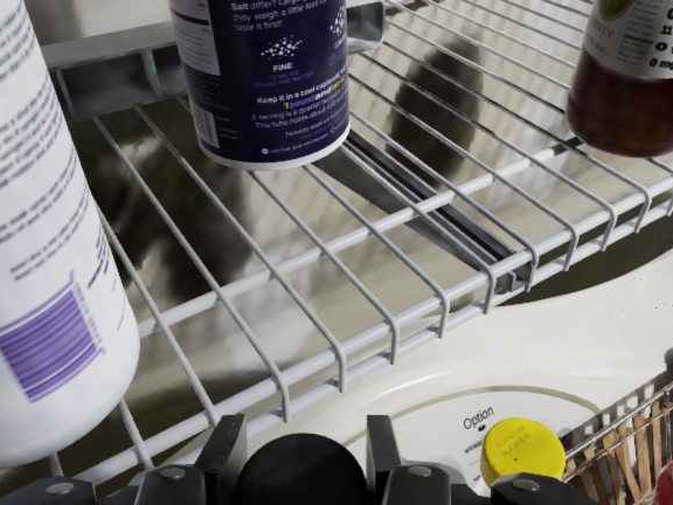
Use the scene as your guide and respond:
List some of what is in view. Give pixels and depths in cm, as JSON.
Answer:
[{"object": "brown basket", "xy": [615, 442], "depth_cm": 44.4}]

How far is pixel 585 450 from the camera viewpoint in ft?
1.41

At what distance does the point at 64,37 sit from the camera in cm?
42.0

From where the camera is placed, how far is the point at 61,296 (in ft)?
0.57

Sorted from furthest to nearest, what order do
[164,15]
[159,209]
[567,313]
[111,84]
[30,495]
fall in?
[567,313], [164,15], [111,84], [159,209], [30,495]

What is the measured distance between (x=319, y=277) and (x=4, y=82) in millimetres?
576

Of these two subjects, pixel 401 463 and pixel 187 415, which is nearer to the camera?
pixel 401 463

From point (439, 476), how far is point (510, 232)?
182 millimetres

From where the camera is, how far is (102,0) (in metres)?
0.42

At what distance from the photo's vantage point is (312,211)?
64.3 cm

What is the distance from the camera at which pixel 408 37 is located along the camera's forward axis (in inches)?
23.01

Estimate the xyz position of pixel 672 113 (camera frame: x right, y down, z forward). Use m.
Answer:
(0.161, -0.066, 0.298)

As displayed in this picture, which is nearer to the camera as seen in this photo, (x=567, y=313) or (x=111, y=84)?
(x=111, y=84)

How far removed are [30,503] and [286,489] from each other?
0.05m

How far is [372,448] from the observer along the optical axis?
137 mm

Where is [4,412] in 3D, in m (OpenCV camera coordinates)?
(-0.095, 0.046, 0.178)

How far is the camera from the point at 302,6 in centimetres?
26.7

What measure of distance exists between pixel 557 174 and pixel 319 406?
198 mm
